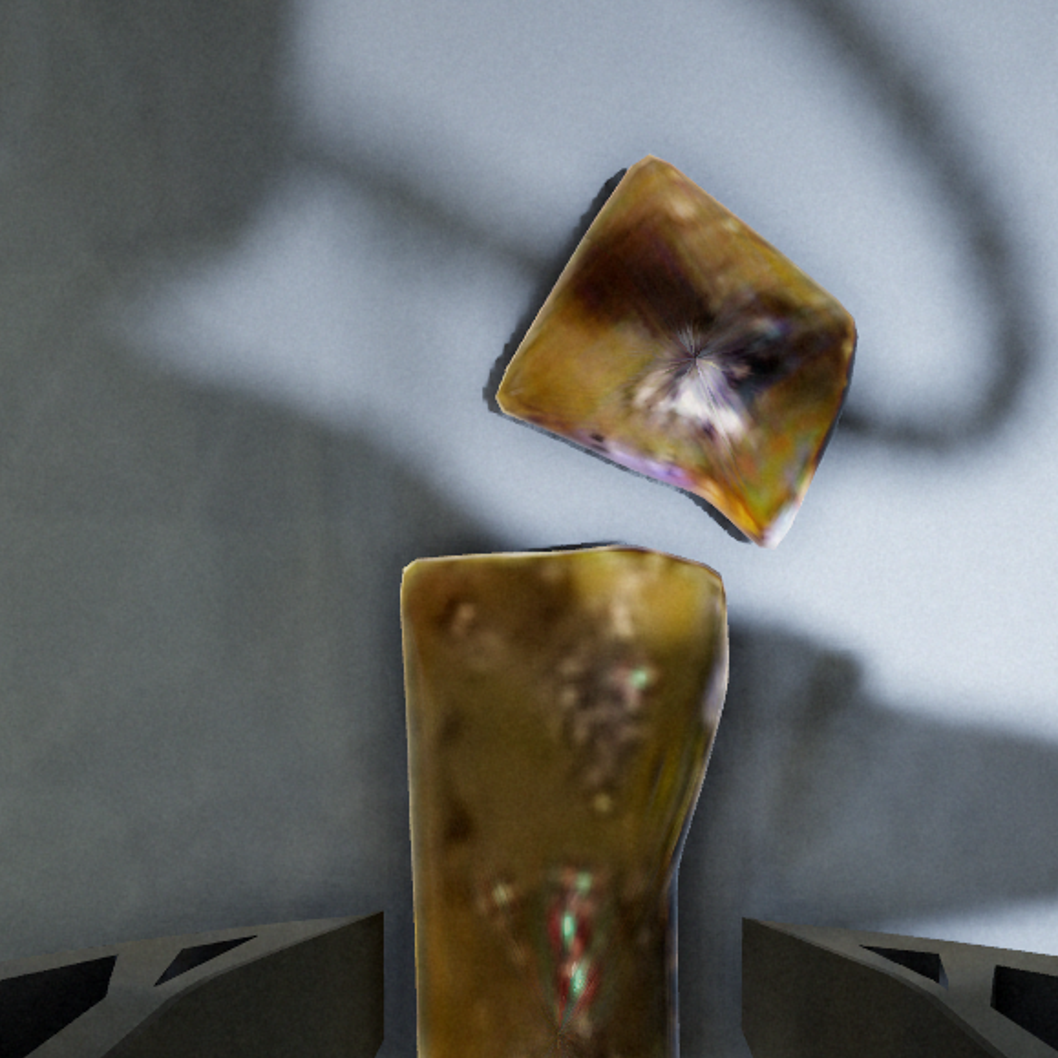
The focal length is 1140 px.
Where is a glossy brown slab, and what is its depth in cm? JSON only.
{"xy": [554, 852], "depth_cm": 9.4}
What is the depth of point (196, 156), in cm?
10.1
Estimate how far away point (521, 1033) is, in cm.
9.5
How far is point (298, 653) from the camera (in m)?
0.105
